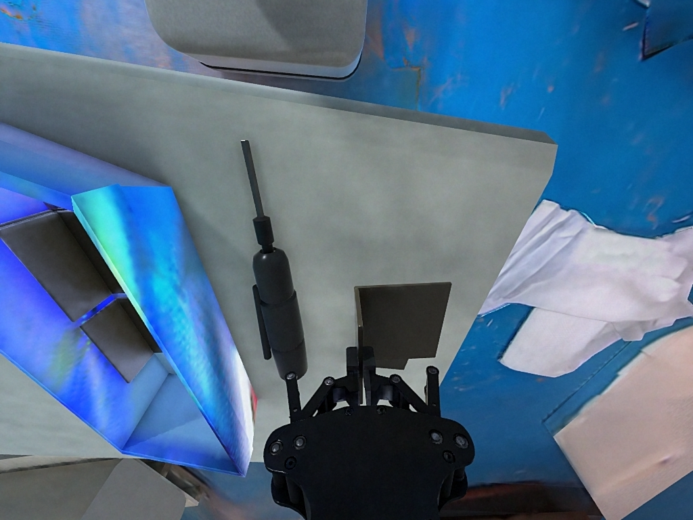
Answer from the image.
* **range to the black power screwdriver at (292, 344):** 0.24 meters
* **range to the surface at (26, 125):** 0.17 meters
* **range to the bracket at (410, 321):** 0.19 meters
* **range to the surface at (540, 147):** 0.19 meters
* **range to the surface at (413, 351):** 0.20 meters
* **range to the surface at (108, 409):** 0.23 meters
